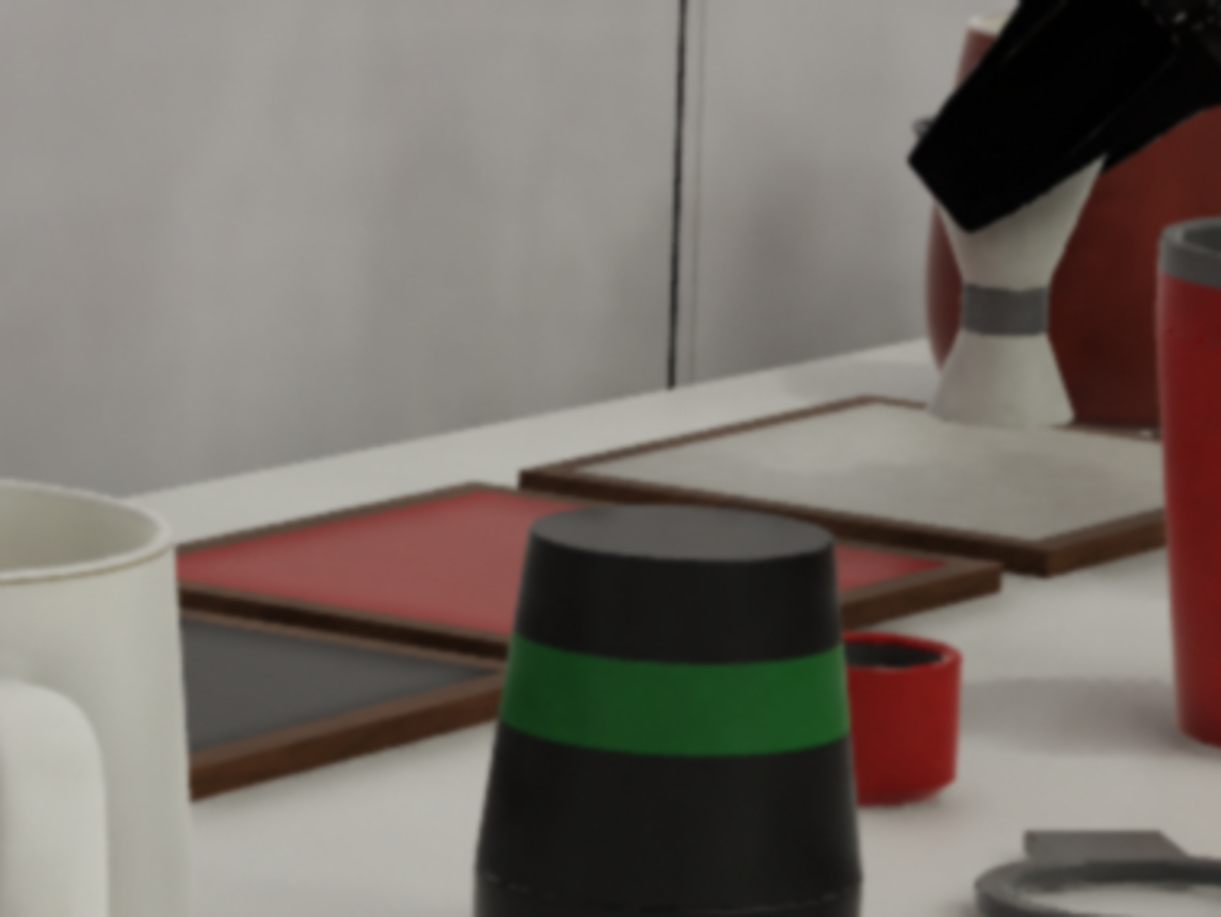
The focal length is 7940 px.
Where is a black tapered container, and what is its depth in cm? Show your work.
Pixel: (647, 800)
Edges: (493, 757), (853, 770)
Apparent span = √((853 − 493)² + (770 − 757)²) = 360 px
True span ≈ 5.6 cm
Depth = focal length × true span / apparent span = 7940 × 5.6 / 360 = 123.5 cm
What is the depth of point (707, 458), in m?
1.703
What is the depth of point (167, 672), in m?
1.121
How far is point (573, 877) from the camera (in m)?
1.230
